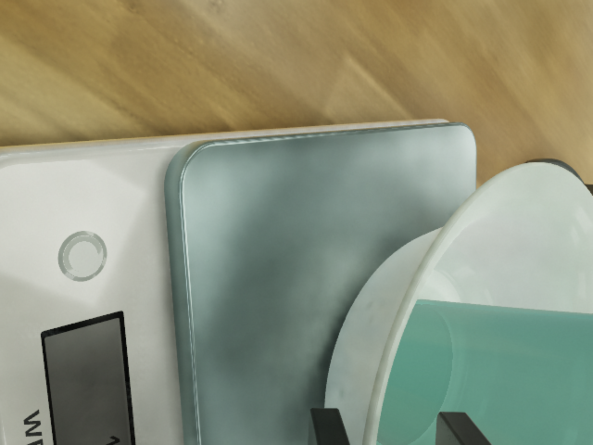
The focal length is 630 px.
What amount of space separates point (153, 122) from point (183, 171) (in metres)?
0.029

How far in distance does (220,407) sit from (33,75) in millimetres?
104

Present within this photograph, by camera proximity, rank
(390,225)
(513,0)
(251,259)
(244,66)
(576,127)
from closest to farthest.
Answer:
(251,259), (244,66), (390,225), (513,0), (576,127)

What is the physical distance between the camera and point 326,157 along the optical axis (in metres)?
0.203

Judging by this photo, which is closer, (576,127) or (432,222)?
(432,222)

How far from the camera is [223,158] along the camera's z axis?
0.576 feet

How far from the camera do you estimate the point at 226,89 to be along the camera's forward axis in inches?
8.08

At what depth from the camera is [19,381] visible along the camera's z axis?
0.495 feet

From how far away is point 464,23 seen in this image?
29.3cm

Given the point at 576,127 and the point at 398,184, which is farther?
the point at 576,127

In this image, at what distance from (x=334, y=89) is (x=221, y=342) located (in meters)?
0.108

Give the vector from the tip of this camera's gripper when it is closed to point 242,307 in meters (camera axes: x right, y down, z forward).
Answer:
(-0.038, -0.031, 0.028)

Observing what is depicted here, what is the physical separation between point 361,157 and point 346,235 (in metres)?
0.027

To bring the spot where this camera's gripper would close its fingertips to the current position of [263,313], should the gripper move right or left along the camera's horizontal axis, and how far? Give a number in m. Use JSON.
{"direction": "left", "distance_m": 0.032}

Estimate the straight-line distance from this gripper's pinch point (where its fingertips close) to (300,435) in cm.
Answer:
5.6

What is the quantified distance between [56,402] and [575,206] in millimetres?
178

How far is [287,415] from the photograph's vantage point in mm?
203

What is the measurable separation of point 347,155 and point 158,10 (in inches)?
2.92

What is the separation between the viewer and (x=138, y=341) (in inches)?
6.76

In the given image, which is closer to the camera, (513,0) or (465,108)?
(465,108)

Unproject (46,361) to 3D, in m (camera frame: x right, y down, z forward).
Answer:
(-0.061, 0.034, 0.155)

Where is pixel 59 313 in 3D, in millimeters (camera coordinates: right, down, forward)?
(-58, 23, 156)

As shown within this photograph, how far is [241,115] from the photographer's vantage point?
0.690 feet

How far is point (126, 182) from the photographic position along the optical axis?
0.165 meters

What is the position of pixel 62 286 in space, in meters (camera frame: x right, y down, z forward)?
(-0.058, 0.016, 0.156)

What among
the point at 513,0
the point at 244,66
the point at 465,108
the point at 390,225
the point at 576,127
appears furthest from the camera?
the point at 576,127
